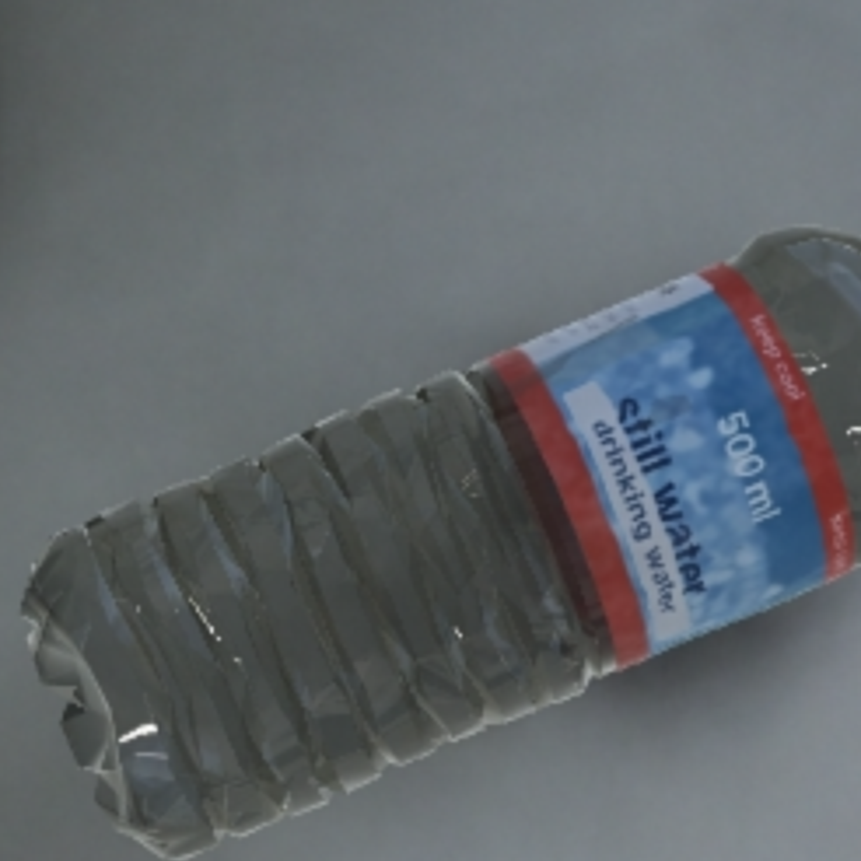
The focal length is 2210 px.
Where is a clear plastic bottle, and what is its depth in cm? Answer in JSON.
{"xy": [579, 442], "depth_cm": 37.8}
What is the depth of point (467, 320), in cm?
46.5
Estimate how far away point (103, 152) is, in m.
0.492
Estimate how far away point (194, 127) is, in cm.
49.3
